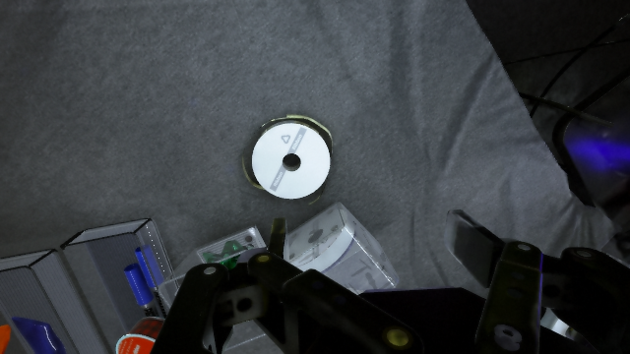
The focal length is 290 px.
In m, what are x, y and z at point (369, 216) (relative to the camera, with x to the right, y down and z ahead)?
(0.068, 0.049, 0.359)

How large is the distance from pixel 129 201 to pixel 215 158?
0.108m

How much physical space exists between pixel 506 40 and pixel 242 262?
1246 mm

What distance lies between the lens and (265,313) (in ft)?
0.355

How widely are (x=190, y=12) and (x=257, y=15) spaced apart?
6.2 centimetres

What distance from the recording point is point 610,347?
0.092 m

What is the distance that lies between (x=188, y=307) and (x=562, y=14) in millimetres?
1419

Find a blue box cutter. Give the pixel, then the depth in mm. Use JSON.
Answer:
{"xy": [44, 339], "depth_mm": 303}

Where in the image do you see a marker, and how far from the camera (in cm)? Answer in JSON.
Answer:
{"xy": [140, 294], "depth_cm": 33.0}

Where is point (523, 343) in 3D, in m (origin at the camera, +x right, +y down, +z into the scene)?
(0.047, 0.037, 0.065)

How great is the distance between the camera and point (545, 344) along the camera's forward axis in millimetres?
72

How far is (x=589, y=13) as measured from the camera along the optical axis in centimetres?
101.4

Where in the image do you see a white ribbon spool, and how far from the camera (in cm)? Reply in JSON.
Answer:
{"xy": [267, 152], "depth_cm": 30.2}

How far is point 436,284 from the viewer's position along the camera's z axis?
0.400 meters

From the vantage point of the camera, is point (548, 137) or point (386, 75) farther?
point (548, 137)

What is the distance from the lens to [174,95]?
0.968ft

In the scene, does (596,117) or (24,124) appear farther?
(596,117)

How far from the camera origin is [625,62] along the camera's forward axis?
1.081 m

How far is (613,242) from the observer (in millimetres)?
386

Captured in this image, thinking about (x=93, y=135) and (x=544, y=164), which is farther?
(x=544, y=164)
